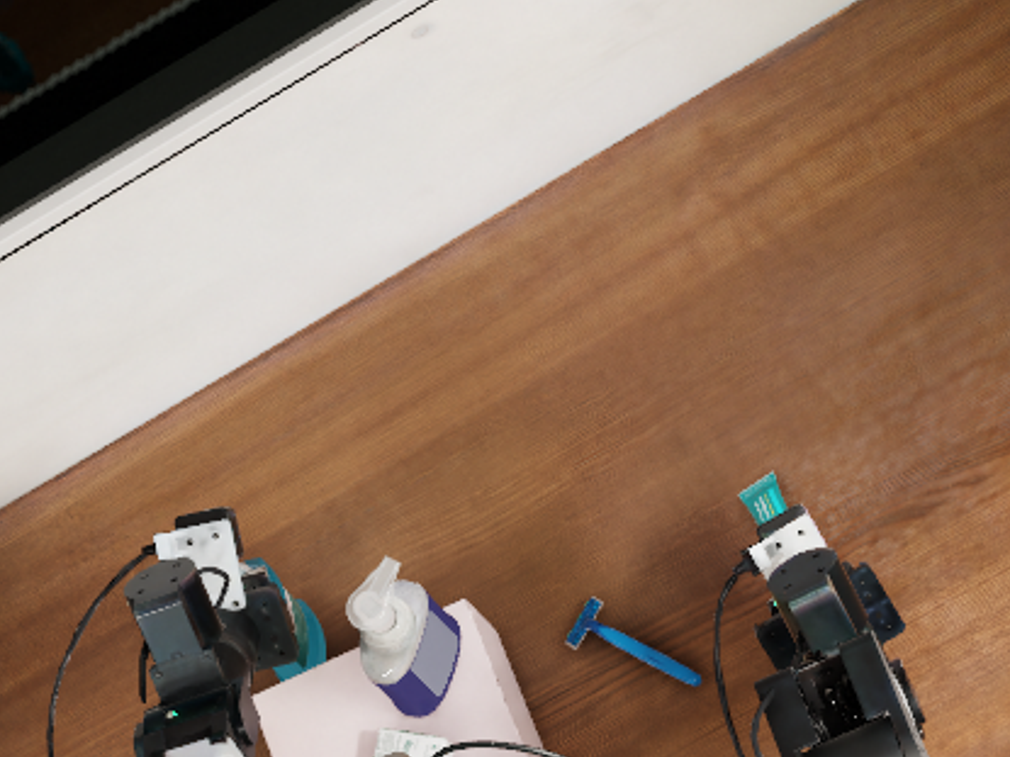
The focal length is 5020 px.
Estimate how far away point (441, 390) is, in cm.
408.0
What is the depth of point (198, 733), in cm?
364.7
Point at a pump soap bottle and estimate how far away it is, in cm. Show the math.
Pixel: (436, 638)
Edges: (387, 694), (440, 606)
Size in pixels = sqrt((440 - 387)^2 + (694 - 606)^2) = 103 px
Real size ≈ 8.0 cm
Depth = focal length * real size / size in pixels = 5020 * 8.0 / 103 = 389.9 cm
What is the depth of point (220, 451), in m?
4.116
